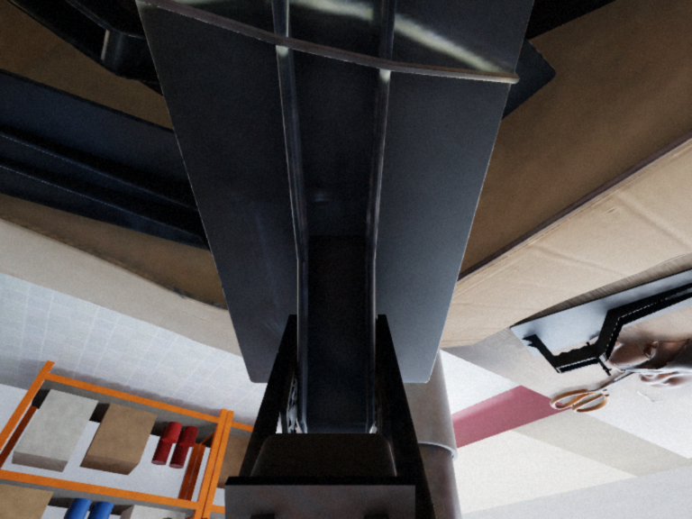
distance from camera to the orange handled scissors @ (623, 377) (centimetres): 70.2
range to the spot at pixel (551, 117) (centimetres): 23.9
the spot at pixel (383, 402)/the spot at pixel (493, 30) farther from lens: spot at pixel (383, 402)
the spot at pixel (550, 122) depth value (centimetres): 23.9
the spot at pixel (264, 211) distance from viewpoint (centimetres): 14.0
